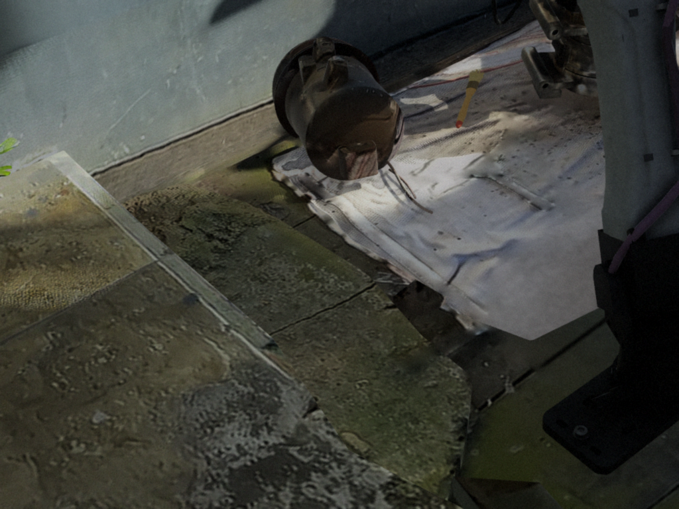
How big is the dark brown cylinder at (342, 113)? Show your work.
Actual span ≈ 17.9 cm
Edges: (291, 49), (385, 166)
Apparent span = √((385 − 291)² + (166 − 49)²) = 150 px
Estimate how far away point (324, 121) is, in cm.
100.5
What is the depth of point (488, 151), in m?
1.081
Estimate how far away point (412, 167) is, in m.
1.070
